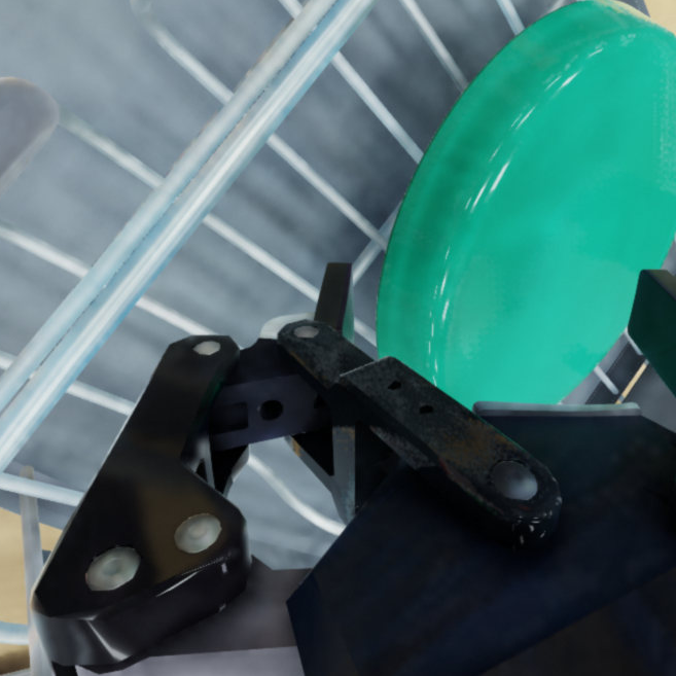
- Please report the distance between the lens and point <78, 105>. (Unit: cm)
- approximately 15.7cm
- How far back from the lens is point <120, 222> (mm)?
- approximately 177mm
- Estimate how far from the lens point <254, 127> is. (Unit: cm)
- approximately 8.5cm
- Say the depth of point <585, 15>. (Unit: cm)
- approximately 15.4cm
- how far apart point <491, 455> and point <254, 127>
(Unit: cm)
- approximately 6.1cm
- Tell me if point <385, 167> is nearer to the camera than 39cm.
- yes
